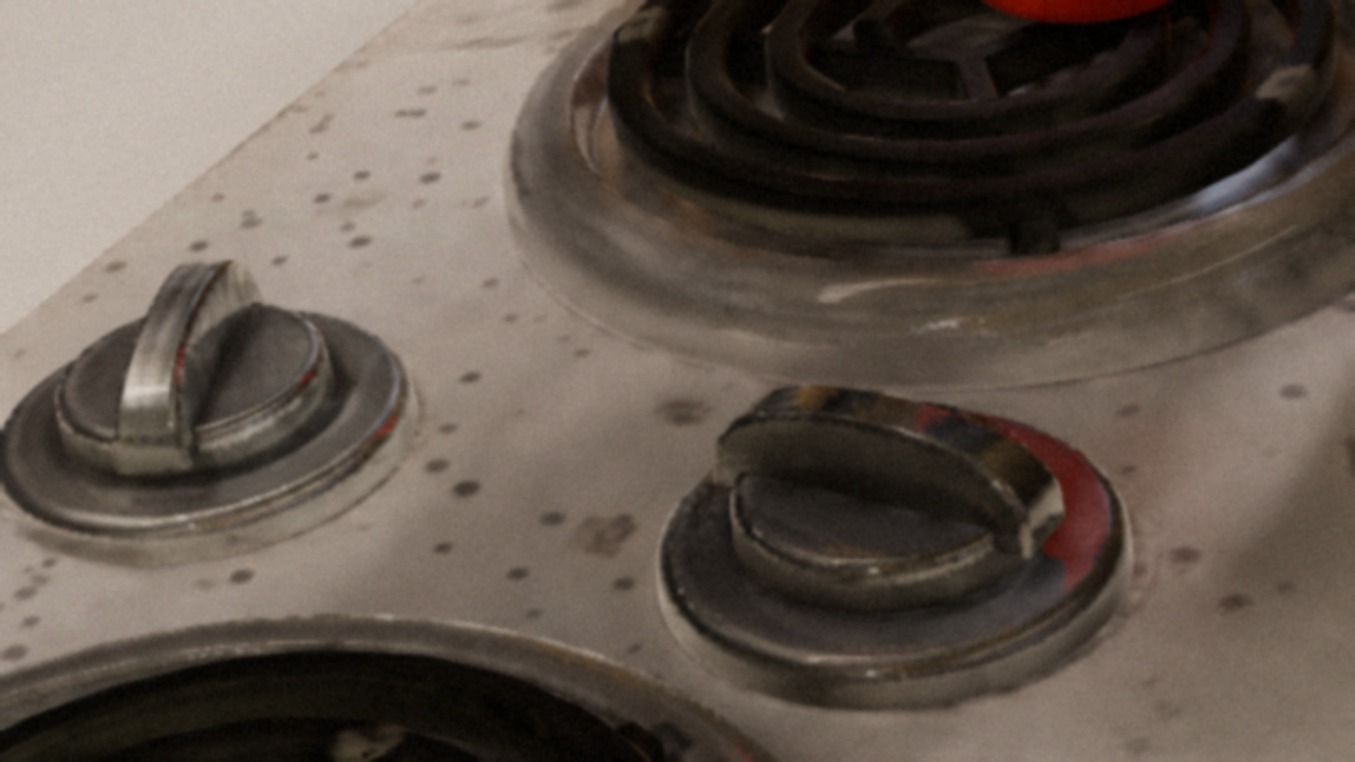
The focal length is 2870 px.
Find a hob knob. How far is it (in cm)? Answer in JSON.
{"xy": [962, 506], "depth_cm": 31.0}
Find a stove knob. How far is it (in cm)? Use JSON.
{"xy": [197, 388], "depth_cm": 35.1}
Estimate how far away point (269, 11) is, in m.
1.953
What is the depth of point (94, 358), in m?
0.366
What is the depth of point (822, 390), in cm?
32.1
